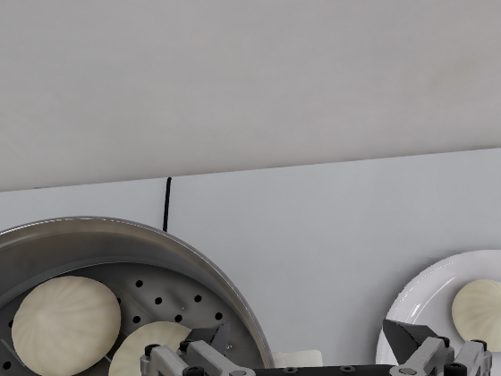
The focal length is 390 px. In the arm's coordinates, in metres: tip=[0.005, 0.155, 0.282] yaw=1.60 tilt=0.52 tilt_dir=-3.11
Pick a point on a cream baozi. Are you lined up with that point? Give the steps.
Cream baozi: at (491, 301)
Going straight down, the gripper lands at: (297, 368)
Gap right in the image ~ 0.213 m
Gap up in the image ~ 0.063 m
Image right, in the arm's axes = (cos(yaw), sin(yaw)) = (cos(1.60), sin(1.60)) = (-0.029, 1.000)
Image up, in the arm's axes = (-sin(yaw), cos(yaw)) = (-1.000, -0.029)
Move = gap right * image right + gap up * image up = 0.213 * (-0.029, 1.000) + 0.063 * (-1.000, -0.029) = (-0.069, 0.211) m
Target = tip + move = (0.005, 0.155) + (-0.069, 0.211) = (-0.064, 0.366) m
Distance to move = sqrt((-0.069)**2 + 0.211**2) = 0.222 m
Lined up (within 0.02 m)? 0.222 >= 0.02, so no
